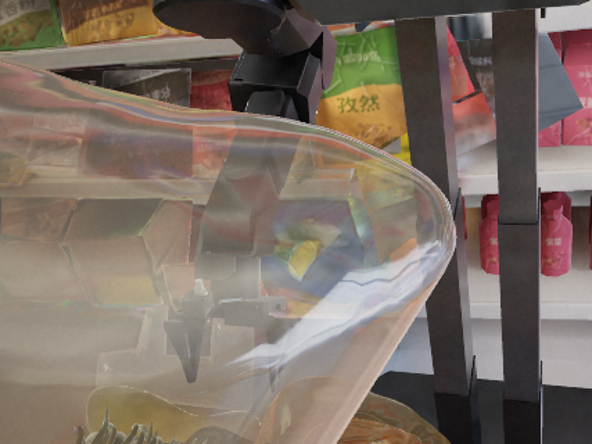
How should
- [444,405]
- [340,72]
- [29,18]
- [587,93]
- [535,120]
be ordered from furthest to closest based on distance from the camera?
[29,18] > [587,93] > [340,72] > [444,405] > [535,120]

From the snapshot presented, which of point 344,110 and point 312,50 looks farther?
point 344,110

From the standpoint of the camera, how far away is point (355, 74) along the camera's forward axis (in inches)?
55.34

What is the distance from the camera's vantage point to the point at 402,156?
1.50 meters

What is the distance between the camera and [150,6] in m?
1.58

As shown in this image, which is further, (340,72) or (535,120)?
(340,72)

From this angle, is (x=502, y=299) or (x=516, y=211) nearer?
(x=516, y=211)

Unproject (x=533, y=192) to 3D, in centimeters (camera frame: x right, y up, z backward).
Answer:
(26.1, 3.3, -81.9)

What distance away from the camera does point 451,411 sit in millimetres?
1073

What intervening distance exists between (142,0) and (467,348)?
1.03 meters

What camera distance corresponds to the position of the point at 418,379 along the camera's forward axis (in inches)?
60.56

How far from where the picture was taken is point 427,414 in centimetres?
146.3

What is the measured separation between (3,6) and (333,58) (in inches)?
42.04

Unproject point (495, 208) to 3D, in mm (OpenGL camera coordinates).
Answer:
(489, 32, -1818)

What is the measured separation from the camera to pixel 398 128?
1.45 metres

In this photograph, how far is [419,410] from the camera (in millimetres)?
1475

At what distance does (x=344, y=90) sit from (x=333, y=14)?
2.692 feet

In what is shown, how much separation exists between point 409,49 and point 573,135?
3.247ft

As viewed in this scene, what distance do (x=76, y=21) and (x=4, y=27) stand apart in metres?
0.21

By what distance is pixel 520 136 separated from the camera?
0.78 m

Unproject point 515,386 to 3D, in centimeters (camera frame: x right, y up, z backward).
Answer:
(29.7, -22.3, -100.8)

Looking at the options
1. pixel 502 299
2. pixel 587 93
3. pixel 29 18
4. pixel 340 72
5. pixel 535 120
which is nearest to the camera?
pixel 535 120

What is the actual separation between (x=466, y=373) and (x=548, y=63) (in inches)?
27.79
